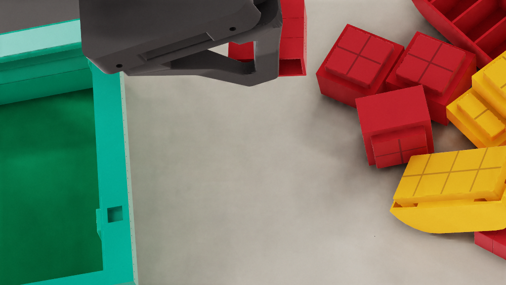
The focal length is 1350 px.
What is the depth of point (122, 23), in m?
0.484
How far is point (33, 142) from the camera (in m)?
0.683
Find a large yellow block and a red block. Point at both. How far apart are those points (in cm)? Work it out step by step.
Large yellow block: at (446, 198), depth ≈ 59.5 cm
Red block: at (400, 139), depth ≈ 61.9 cm
Difference in the image plane ≈ 3.1 cm
Depth difference = 61.9 - 59.5 = 2.4 cm
Total distance = √(difference in the image plane² + depth difference²) = √(3.1² + 2.4²) = 3.9 cm
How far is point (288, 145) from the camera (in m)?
0.660
